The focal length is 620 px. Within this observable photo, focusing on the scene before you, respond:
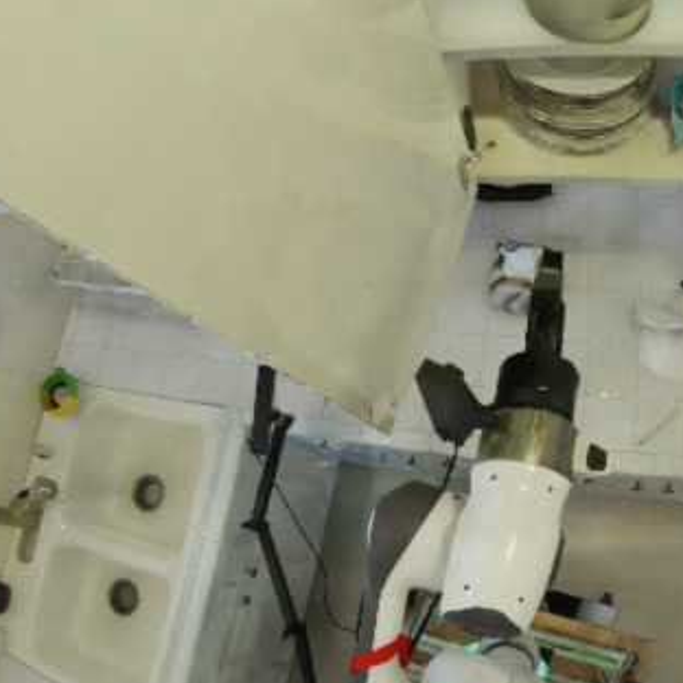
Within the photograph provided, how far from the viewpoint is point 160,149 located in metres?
0.29

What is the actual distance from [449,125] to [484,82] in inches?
11.09

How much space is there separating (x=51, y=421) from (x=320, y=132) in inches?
58.04

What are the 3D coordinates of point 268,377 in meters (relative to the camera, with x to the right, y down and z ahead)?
(-0.139, 0.069, 1.165)

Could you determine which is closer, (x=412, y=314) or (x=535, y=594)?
(x=535, y=594)

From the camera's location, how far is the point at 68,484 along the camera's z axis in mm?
1540

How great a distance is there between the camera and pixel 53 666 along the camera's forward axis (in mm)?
1374

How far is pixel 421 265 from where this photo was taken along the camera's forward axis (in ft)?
2.36

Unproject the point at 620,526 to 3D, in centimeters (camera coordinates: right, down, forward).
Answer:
(96.8, 61.6, 190.3)

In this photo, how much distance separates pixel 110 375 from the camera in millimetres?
1583

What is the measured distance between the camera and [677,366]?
113.4 centimetres

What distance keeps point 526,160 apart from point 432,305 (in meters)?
0.26

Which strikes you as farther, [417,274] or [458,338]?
[458,338]

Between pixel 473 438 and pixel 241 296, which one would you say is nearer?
pixel 241 296

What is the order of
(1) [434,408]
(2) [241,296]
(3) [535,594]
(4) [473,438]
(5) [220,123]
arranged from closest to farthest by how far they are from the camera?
(5) [220,123] → (2) [241,296] → (3) [535,594] → (1) [434,408] → (4) [473,438]

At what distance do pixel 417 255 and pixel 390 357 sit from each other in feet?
0.40

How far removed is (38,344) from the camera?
5.230 feet

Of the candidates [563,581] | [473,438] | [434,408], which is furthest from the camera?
[563,581]

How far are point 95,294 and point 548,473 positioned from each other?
150.5cm

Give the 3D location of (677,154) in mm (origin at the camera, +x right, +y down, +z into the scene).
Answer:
(493, -246, 772)

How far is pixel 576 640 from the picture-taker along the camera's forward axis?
1.15 m

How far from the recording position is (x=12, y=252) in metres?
1.47

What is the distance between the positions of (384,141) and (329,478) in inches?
66.90
